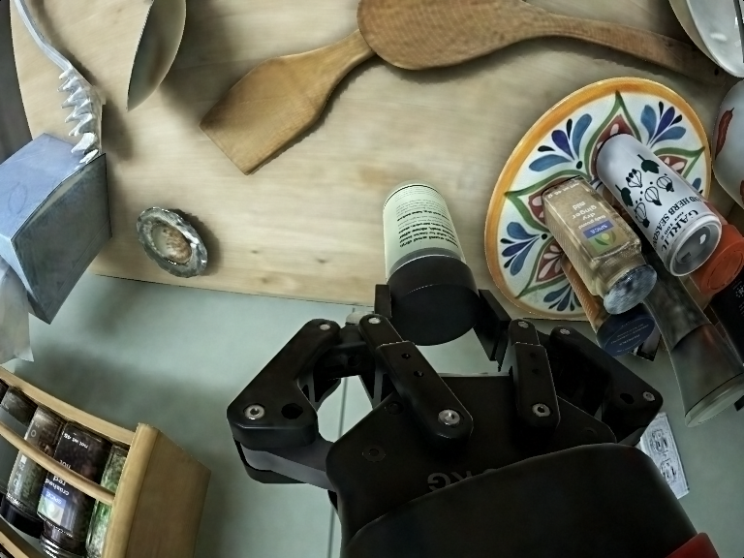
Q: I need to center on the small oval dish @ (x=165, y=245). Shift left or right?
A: Left
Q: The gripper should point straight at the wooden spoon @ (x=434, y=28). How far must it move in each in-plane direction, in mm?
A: 6 millimetres right; 160 millimetres up
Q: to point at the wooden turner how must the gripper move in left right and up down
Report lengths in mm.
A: 98 millimetres left; 130 millimetres up
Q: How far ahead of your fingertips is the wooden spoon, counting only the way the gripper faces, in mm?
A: Around 43 millimetres
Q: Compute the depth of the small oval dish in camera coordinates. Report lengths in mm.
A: Around 287 millimetres
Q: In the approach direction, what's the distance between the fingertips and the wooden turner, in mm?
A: Around 63 millimetres
